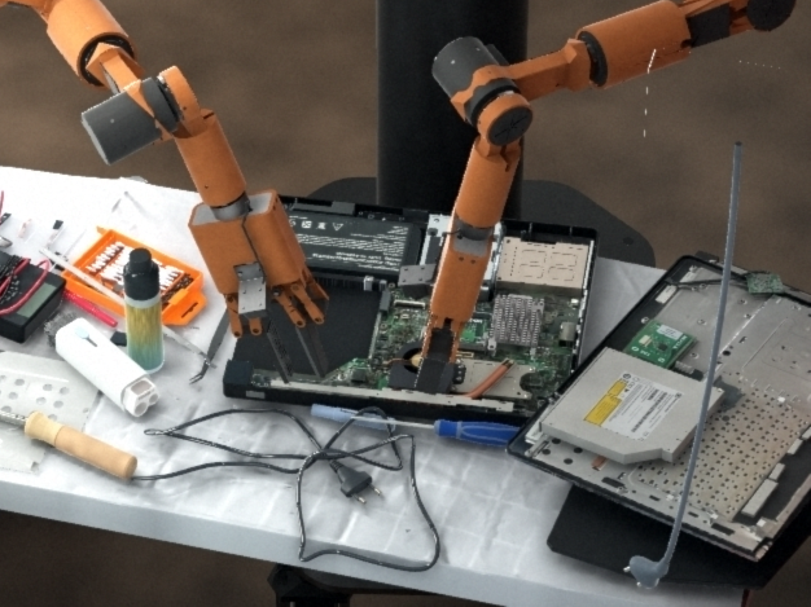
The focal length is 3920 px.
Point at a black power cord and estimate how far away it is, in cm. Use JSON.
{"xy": [345, 474], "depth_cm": 371.7}
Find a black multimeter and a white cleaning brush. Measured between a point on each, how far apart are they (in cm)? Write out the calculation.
Black multimeter: at (17, 293), depth ≈ 387.7 cm
White cleaning brush: at (109, 379), depth ≈ 378.3 cm
Offset in the image plane ≈ 12.7 cm
Depth offset = 387.7 − 378.3 = 9.4 cm
Straight-line distance = √(offset in the image plane² + depth offset²) = √(12.7² + 9.4²) = 15.8 cm
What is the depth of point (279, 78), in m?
5.273
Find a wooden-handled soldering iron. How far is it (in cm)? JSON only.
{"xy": [44, 430], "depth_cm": 374.8}
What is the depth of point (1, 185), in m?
4.032
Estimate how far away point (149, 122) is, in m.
3.527
